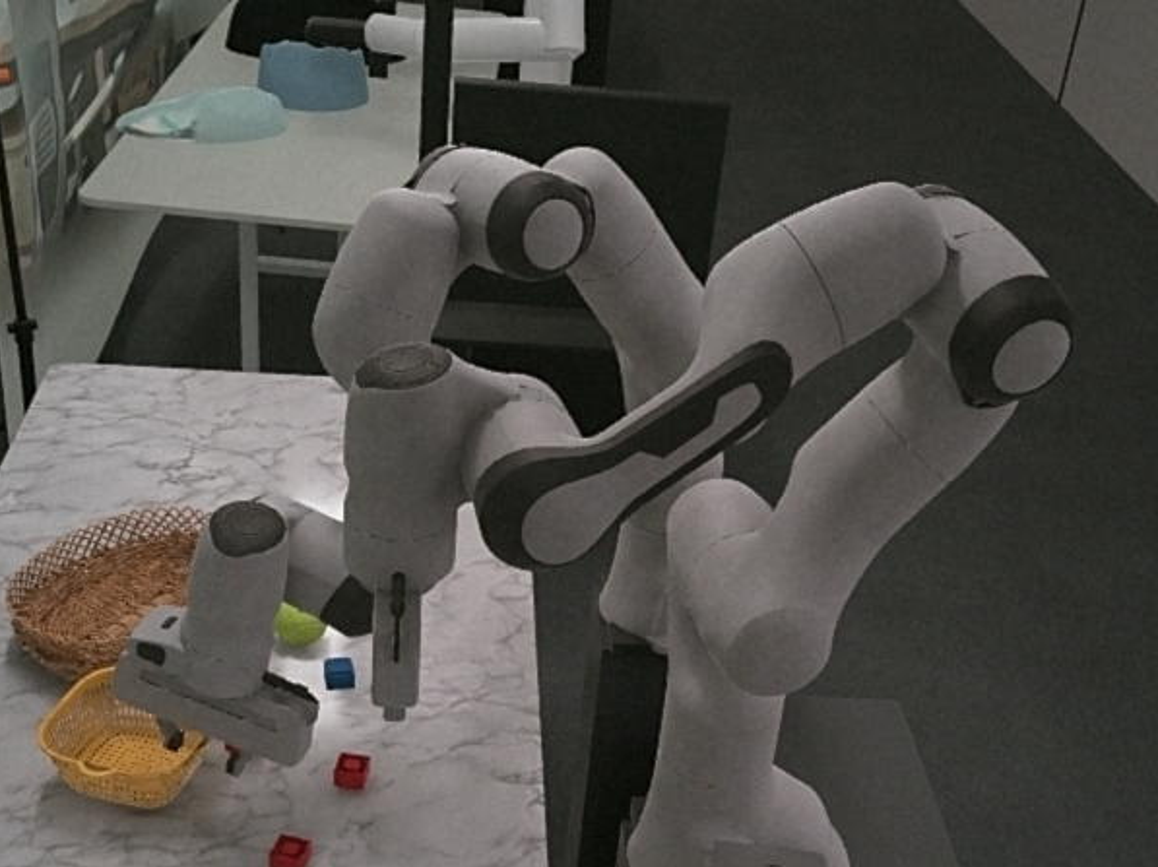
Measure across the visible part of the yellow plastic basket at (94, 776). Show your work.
Real size ≈ 15.8 cm
Opposite edges: (58, 703), (180, 789)
Size in pixels = √((180 − 58)² + (789 − 703)²) = 149 px
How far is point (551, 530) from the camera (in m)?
1.168
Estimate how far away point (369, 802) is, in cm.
168.5
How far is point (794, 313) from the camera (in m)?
1.220
